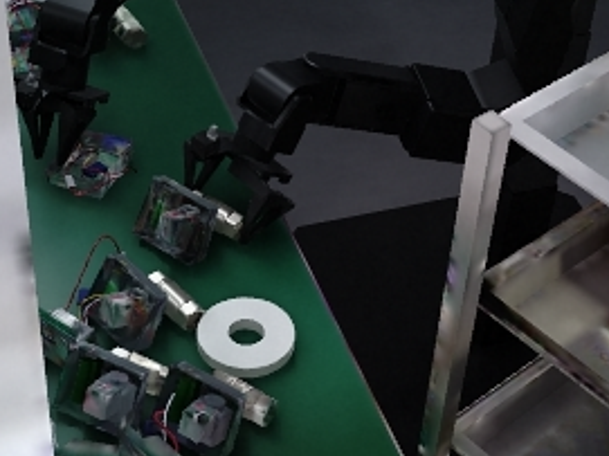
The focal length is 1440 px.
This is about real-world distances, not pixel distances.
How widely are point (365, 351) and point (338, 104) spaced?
0.721m

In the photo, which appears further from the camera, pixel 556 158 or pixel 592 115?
pixel 592 115

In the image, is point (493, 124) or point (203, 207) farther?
point (203, 207)

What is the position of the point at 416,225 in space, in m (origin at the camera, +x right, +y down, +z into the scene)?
(0.207, -0.005, 2.659)

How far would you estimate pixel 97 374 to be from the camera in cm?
157.4

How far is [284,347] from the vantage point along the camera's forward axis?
165.9 centimetres

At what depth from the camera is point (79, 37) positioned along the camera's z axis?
1.787 meters

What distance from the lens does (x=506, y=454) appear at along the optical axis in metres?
1.570

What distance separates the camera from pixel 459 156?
1.857 metres

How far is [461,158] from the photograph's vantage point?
1861 millimetres

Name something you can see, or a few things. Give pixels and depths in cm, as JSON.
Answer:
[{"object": "white tape roll", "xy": [250, 362], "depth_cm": 163.8}, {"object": "valve assembly", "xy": [189, 400], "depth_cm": 155.6}, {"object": "grey valve housing", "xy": [171, 216], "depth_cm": 173.1}]

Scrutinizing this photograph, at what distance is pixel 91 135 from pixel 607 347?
80.5 cm

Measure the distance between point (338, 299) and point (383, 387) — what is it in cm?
21.1

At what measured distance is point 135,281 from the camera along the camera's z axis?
65.78 inches

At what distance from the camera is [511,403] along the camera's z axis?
1.591 m

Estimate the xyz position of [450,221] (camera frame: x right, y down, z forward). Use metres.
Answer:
(0.271, -0.013, 2.674)

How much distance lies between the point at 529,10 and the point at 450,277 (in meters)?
0.518
